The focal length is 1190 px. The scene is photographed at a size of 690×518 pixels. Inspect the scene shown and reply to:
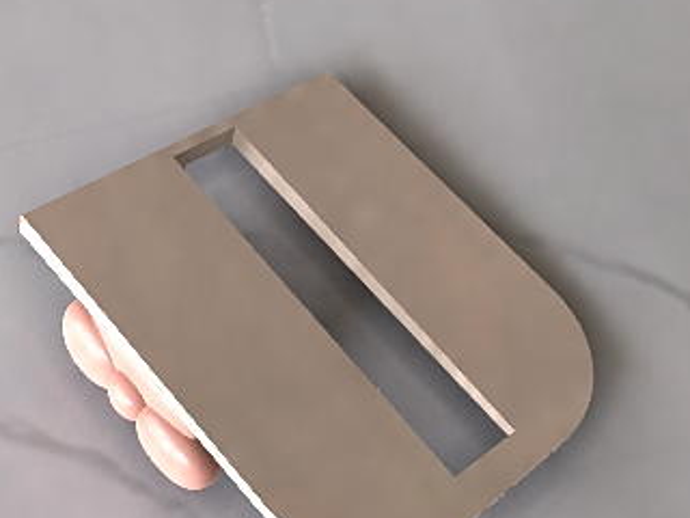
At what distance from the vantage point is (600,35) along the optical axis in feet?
1.313

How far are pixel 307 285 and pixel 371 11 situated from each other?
10.5 cm

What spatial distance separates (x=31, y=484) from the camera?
1.097ft

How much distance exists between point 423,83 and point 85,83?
0.112m

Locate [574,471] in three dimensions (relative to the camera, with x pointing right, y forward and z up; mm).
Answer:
(64, 334, -59)

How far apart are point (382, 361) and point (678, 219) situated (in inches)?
4.06

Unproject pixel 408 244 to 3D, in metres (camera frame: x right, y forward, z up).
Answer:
(0.019, 0.351, 0.004)

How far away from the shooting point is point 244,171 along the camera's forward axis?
0.378m

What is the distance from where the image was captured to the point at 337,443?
0.309 metres

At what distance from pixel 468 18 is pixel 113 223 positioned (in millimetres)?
148

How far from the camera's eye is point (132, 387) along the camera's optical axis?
1.041 feet

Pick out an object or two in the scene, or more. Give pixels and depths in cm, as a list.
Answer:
- slotted plate (337, 456): 30.7 cm

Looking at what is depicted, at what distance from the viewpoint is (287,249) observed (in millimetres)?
366

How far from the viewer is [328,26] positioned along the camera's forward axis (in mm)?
403

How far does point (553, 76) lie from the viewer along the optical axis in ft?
1.289
